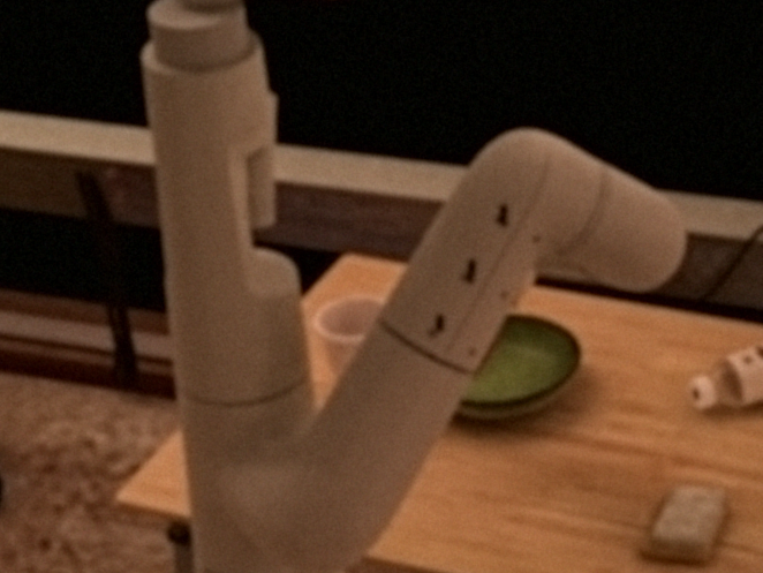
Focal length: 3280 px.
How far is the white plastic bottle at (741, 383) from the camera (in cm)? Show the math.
True size ≈ 6.2 cm
Edges: (731, 355), (748, 403)
Size in pixels = √((748 - 731)² + (403 - 355)²) = 51 px
Distance from the camera = focal length × true size / size in pixels = 3280 × 6.2 / 51 = 398.7 cm
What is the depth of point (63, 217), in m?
5.060
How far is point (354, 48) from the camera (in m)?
4.661
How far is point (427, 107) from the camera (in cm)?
466.1
